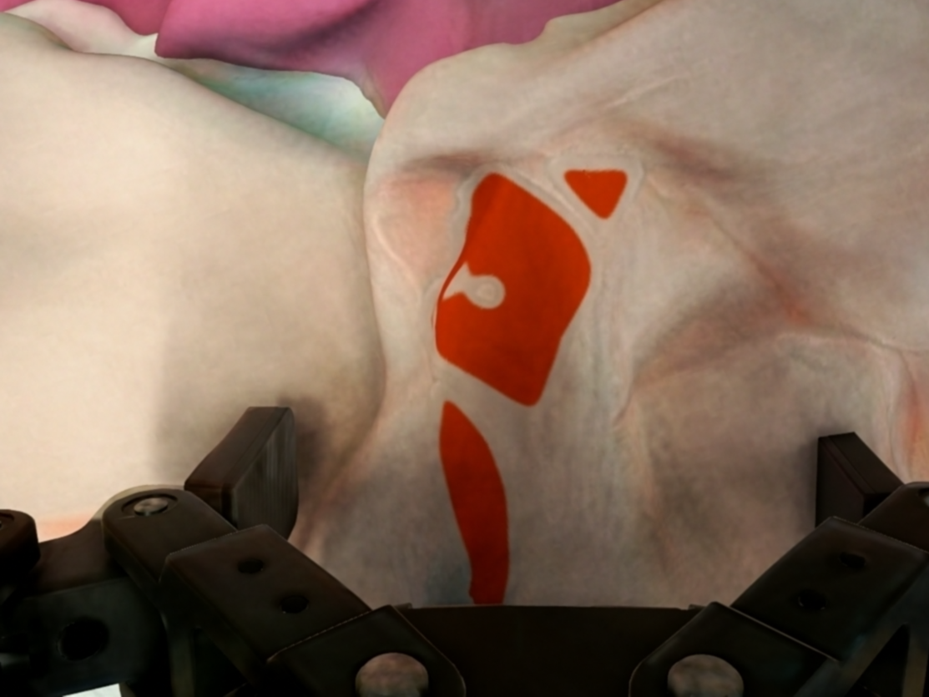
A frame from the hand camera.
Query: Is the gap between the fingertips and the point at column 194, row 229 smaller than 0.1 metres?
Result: yes
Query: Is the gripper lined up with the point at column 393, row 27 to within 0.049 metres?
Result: no
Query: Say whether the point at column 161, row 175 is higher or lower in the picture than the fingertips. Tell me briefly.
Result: The point at column 161, row 175 is higher in the picture.
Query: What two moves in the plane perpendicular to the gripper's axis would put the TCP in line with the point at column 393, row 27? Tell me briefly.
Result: It's 0.030 metres to the left and 0.074 metres up.
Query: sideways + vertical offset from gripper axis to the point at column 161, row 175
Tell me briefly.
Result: Shift 0.070 metres to the left and 0.047 metres up.
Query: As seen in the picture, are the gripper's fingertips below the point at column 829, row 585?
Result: No.
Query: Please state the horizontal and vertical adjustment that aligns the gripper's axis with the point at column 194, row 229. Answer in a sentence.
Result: The gripper should go 0.063 metres to the left and 0.037 metres up.
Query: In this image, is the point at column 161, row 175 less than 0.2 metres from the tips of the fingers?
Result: yes
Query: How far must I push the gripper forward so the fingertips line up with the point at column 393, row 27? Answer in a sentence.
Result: For the fingertips to be even with the point at column 393, row 27, the arm must advance 0.037 metres.
